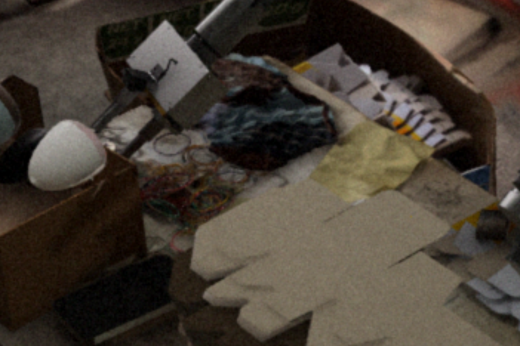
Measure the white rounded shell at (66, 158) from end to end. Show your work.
Physical size ≈ 9.1 cm
Endpoints: (38, 187), (93, 133)
Apparent size = √((93 - 38)² + (187 - 133)²) = 77 px
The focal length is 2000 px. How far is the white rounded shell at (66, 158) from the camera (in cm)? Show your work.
Depth = focal length · physical size / apparent size = 2000 · 9.1 / 77 = 236.4 cm
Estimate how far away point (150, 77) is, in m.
2.48
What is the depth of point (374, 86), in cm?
308.3
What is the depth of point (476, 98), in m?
3.02
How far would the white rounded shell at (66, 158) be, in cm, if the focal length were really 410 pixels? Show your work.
Depth = focal length · physical size / apparent size = 410 · 9.1 / 77 = 48.5 cm
